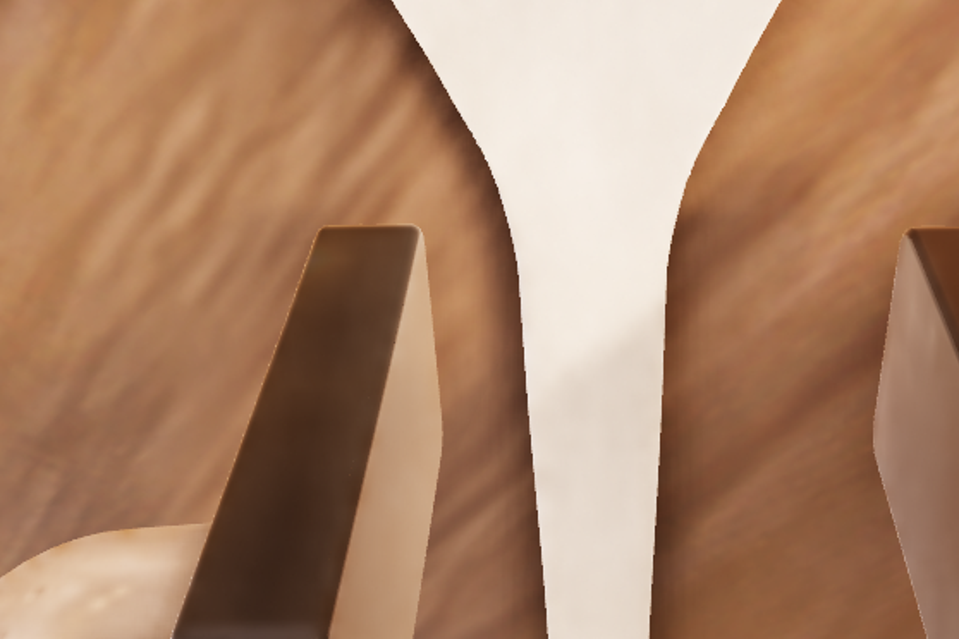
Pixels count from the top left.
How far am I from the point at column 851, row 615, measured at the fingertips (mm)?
69 mm
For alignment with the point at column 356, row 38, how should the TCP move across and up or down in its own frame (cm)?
Left: 2.5 cm, up: 1.3 cm
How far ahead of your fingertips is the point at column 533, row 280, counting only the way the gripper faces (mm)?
13 mm
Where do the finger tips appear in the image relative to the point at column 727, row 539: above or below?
Above
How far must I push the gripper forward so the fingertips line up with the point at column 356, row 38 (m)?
0.024 m
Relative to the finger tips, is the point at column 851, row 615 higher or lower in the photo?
Lower
